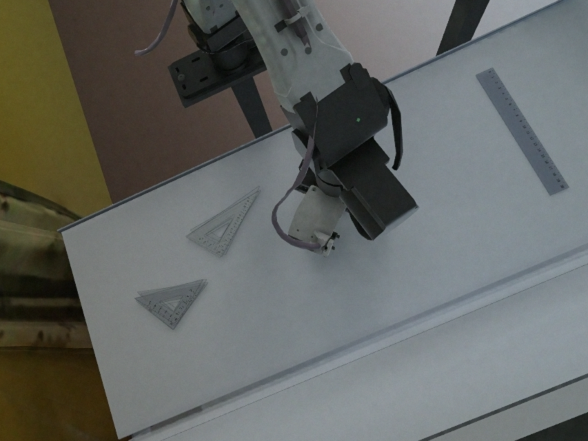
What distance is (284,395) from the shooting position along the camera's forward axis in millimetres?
396

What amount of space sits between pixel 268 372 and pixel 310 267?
16.2cm

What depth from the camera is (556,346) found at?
0.633 ft

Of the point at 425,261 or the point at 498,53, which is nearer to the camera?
the point at 425,261

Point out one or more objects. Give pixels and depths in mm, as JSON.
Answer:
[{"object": "small set square", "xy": [189, 287], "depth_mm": 623}, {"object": "ruler", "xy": [504, 109], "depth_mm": 638}, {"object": "long set square", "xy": [236, 220], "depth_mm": 640}]

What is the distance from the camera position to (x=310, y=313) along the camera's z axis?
0.607m

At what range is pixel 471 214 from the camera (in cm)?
61.2

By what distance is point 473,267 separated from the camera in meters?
0.597

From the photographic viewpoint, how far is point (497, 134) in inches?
24.94

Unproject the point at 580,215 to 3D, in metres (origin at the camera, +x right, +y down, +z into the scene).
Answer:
(0.392, -0.007, 0.597)

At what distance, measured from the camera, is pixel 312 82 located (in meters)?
0.330

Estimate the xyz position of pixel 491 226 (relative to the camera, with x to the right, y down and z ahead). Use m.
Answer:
(0.278, 0.008, 0.606)

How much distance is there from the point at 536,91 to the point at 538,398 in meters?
0.618

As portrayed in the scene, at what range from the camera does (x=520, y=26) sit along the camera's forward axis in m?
0.666

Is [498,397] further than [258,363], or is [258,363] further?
[258,363]

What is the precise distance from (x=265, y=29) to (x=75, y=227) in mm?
526

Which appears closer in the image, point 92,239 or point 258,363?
point 258,363

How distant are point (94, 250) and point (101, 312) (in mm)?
101
